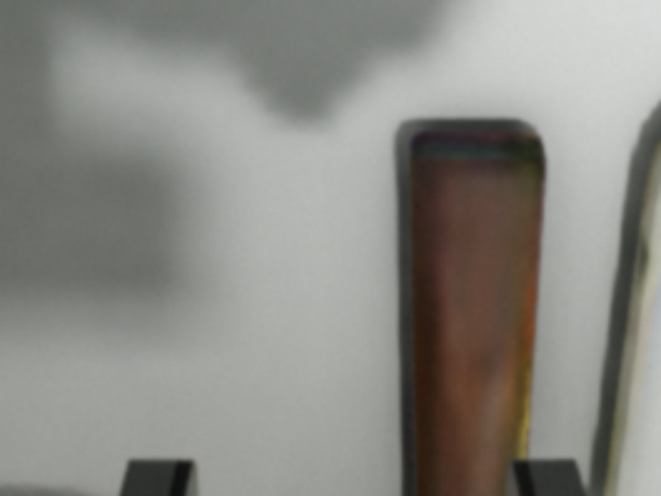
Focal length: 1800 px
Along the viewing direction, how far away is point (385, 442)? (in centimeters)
About 30.5 centimeters.

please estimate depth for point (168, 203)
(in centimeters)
Around 28.5 centimeters.

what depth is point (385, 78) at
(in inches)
It's roughly 10.8 inches from the lens.

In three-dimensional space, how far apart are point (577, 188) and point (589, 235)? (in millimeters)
Roughly 9 millimeters.

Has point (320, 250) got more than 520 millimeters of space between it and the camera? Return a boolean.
False

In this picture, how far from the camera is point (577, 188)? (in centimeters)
Around 28.2 centimeters.

